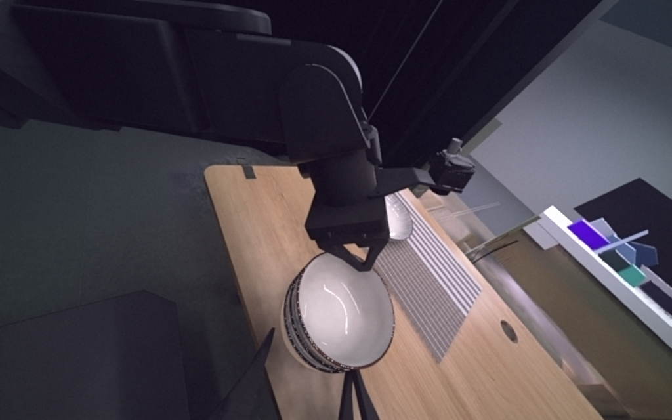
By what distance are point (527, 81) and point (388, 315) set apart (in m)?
1.697

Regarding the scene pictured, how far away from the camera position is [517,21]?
3.761ft

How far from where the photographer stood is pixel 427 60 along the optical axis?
134.9 centimetres

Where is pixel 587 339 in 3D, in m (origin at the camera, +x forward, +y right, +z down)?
(1.198, 1.485, 0.765)

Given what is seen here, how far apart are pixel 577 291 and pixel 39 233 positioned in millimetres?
2546

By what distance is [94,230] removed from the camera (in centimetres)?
76.6

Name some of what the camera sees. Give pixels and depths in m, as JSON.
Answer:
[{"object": "white bowl", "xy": [333, 320], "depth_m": 0.244}]

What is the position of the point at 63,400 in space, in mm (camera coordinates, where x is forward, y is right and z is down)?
(390, -523, 366)

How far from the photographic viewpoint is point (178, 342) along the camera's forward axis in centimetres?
51.3

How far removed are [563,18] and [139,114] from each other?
1.793 meters

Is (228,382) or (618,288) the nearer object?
(228,382)

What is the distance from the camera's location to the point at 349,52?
1.158 metres

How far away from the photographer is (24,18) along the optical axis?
12.3 cm

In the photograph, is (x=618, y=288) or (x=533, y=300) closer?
(x=618, y=288)

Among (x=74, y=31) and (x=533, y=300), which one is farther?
(x=533, y=300)

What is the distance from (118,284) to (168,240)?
0.207 m

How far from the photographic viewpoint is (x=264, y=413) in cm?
67.7

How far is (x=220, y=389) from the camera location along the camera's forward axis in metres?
0.664
